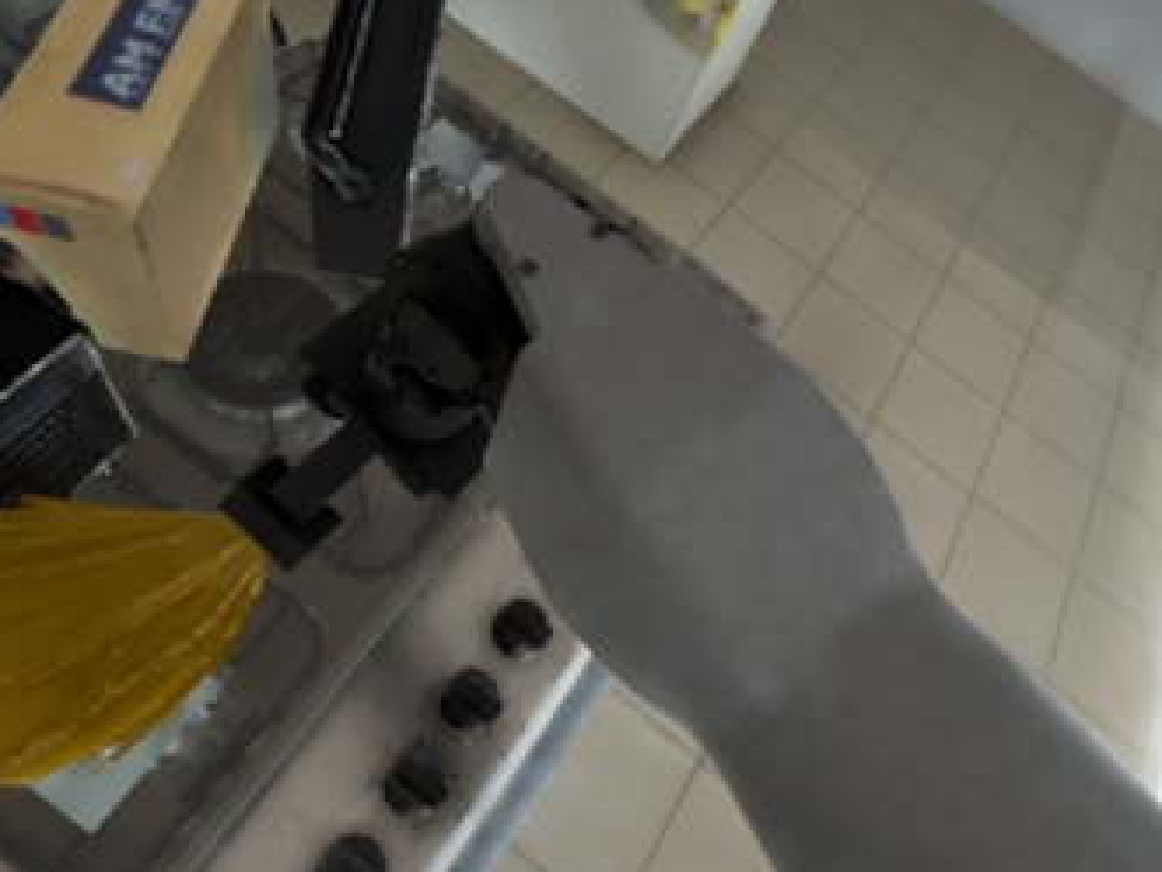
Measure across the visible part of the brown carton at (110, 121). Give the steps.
Actual size ≈ 18.2 cm
Endpoints: (11, 81), (254, 179)
Apparent size = sqrt((254 - 11)^2 + (179 - 81)^2) = 262 px
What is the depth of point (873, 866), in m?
0.203
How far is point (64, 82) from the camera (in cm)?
45.0
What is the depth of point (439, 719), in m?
0.550
